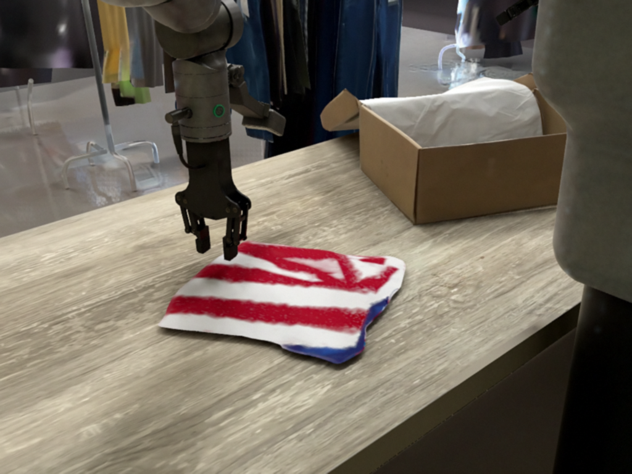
Question: Work out how far the spot at column 318, row 455 is from the spot at column 191, row 419. Give it in millimeters. Use a full sentence.
Answer: As the crow flies, the spot at column 318, row 455 to the spot at column 191, row 419 is 118 mm.

Question: What's the distance from my viewpoint to the spot at column 228, row 268 (millimeters)? Use a full sentence.
Answer: Relative to the camera, the spot at column 228, row 268 sits at a depth of 825 mm.

Question: Where along the depth axis is the spot at column 329, row 431, counting from the camera (millimeters)? Use a full sentence.
Answer: The distance between the lens and the spot at column 329, row 431 is 582 mm.

Question: Depth to the spot at column 261, row 104, please. Give it in millimeters. Use a full sentence.
Answer: The spot at column 261, row 104 has a depth from the camera of 823 mm.

Question: Check whether the distance from the camera to the spot at column 232, row 87 exceeds 2000 mm. Answer yes or no.
Answer: No.

Question: how far away is the spot at column 232, row 87 from the spot at column 228, row 268
Give it in millimeters. Use a full sentence.
Answer: The distance separating the spot at column 228, row 268 and the spot at column 232, row 87 is roughly 210 mm.

Question: How far is the spot at column 318, row 455 from where the picture was taken (millimeters)? Use a full sentence.
Answer: The spot at column 318, row 455 has a depth from the camera of 556 mm.

Question: How far off is the spot at column 565, row 97 from the spot at column 329, row 431 (millimeters)? Use a full sentence.
Answer: The spot at column 565, row 97 lies at a distance from the spot at column 329, row 431 of about 327 mm.

